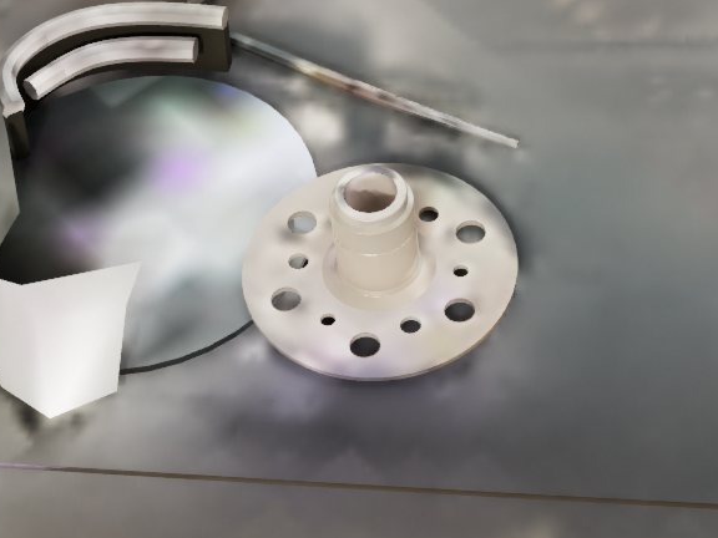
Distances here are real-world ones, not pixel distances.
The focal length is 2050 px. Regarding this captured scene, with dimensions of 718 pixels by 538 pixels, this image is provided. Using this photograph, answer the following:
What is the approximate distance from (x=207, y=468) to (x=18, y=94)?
0.178 metres

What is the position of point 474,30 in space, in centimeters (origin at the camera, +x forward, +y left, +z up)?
(83.0, -4.6, 9.6)

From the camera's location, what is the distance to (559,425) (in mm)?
703

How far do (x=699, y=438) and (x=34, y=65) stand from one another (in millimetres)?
307

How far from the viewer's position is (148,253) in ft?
2.522

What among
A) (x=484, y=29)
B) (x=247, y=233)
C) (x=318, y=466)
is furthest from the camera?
(x=484, y=29)

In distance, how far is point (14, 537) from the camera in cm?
70.1

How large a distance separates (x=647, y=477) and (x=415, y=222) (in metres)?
0.123

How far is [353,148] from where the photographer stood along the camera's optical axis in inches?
31.35

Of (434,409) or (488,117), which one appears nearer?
(434,409)

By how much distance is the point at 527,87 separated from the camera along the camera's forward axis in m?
0.806

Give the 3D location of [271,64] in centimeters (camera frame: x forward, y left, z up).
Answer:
(83.1, 3.6, 8.3)

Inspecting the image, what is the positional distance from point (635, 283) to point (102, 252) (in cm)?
19.9

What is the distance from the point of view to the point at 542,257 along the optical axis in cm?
75.1

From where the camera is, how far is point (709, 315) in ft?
2.380

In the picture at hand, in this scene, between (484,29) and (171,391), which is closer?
(171,391)

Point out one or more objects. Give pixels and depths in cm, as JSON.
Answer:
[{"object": "perforated metal disc", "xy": [365, 282], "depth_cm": 73.5}, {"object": "curved metal shoe", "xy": [125, 29], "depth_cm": 82.1}, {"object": "thin rod", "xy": [335, 81], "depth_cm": 81.3}]

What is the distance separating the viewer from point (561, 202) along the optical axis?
76.7 cm
